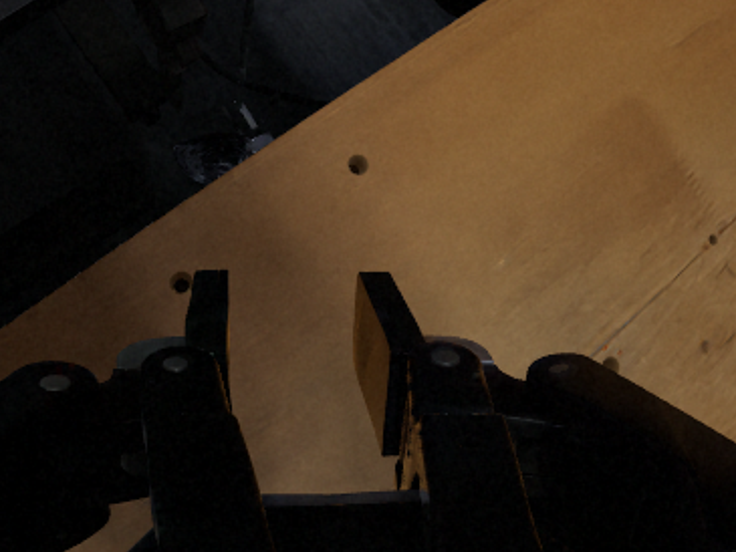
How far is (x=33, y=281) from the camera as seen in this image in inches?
39.84

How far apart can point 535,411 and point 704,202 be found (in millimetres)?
253

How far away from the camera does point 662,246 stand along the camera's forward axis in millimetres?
330

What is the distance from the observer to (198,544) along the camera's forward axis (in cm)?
7.7

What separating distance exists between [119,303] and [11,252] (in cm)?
80.4

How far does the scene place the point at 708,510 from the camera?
0.090m

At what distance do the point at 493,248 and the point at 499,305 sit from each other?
2.2 centimetres

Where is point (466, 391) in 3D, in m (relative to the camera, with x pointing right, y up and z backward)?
(0.015, -0.017, -0.115)

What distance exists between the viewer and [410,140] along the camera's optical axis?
0.310 meters

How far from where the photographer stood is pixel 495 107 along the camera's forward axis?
0.320m

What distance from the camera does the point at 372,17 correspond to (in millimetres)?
1240

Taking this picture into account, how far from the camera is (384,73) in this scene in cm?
31.1

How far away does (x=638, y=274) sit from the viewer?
32.6 cm

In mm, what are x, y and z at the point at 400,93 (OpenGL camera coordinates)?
(14, 72, -311)

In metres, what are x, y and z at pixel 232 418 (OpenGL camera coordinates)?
(-0.017, -0.018, -0.100)

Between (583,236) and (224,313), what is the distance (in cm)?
21.4
